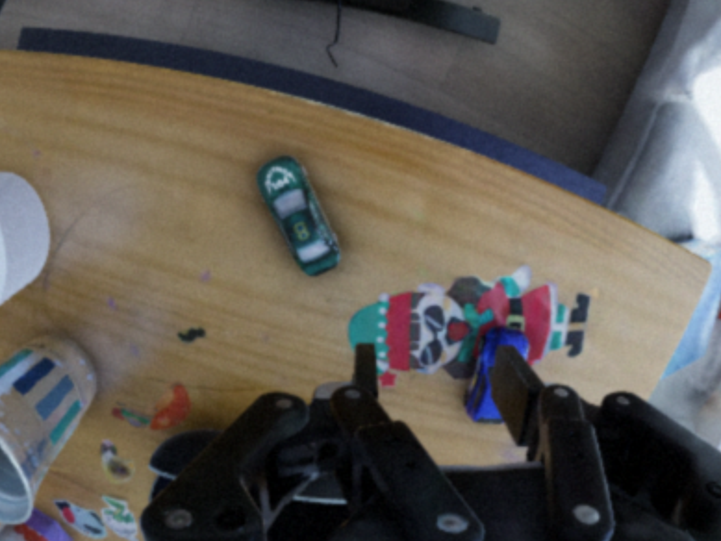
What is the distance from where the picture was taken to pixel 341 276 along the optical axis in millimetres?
285

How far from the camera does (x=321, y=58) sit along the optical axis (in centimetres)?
109.8

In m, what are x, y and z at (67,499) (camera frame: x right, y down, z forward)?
(-0.287, 0.216, 0.348)

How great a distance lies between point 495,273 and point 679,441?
196mm

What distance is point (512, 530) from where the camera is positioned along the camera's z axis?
0.072 meters

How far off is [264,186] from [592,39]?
48.14 inches

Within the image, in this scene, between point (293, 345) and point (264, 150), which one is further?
point (293, 345)

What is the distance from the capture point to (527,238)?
278 mm

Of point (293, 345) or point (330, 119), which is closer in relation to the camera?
point (330, 119)

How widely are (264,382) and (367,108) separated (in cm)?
58.0

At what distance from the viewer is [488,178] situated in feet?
0.877

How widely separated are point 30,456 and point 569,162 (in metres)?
1.298

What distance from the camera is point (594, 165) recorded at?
1169 mm

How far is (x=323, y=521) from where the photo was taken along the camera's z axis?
32.6cm

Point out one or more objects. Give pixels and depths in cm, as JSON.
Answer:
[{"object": "dark green toy car", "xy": [290, 199], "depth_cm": 25.5}, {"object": "silver cup", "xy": [2, 434], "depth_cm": 18.7}]

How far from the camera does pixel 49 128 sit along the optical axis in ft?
0.829

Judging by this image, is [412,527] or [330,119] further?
[330,119]

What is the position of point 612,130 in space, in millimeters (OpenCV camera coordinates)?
(707, -408, 1138)
